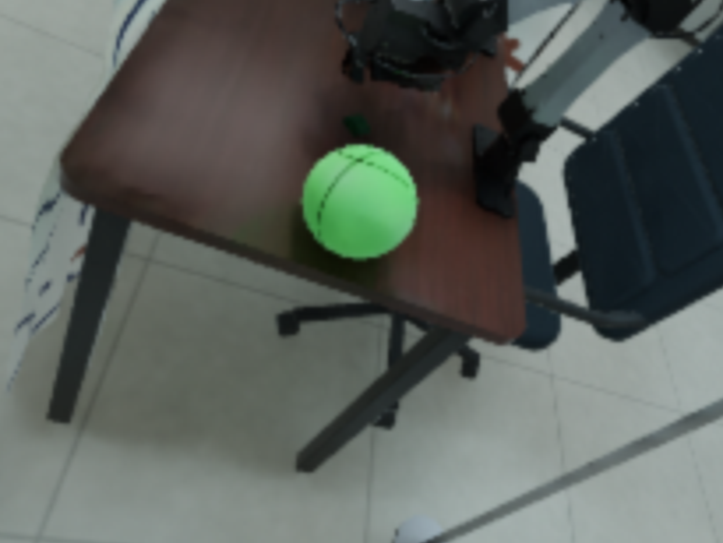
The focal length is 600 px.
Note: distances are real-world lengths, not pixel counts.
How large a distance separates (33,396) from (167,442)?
253 mm

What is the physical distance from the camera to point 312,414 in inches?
57.54

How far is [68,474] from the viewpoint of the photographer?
1.224 meters

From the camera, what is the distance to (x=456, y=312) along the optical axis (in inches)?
31.10

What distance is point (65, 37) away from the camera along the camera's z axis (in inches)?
69.69

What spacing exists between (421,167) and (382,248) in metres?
0.269

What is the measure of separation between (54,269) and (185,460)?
462mm

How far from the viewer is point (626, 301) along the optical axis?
1.109 m

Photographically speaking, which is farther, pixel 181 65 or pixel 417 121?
pixel 417 121

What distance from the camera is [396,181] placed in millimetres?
677

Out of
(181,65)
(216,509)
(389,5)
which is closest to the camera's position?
(389,5)

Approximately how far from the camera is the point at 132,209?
2.262ft

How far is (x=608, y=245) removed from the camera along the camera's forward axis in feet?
3.907

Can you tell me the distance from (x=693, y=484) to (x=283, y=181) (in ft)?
5.879

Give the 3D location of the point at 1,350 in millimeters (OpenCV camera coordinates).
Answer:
(-644, 138, 1293)

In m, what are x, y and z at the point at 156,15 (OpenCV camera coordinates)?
(-0.256, -0.353, 0.855)
